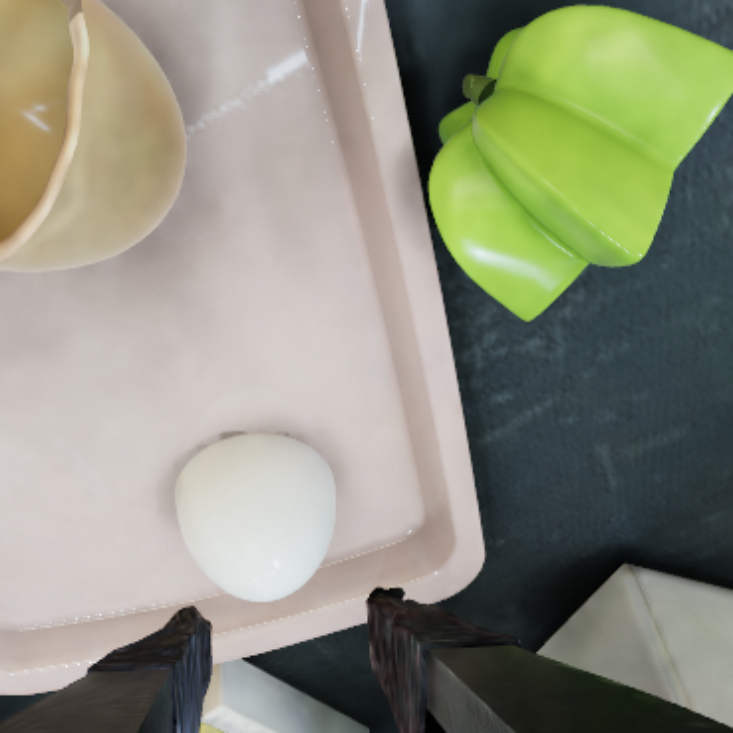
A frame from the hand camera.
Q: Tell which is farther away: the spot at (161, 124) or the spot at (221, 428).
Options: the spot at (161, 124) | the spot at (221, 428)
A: the spot at (221, 428)
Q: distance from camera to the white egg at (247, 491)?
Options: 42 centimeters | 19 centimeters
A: 19 centimeters
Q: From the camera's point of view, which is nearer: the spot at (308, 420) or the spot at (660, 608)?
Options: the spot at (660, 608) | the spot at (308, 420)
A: the spot at (308, 420)
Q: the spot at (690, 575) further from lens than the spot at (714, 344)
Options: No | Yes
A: Yes
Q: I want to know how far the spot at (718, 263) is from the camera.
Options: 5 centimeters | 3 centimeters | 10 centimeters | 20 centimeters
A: 20 centimeters
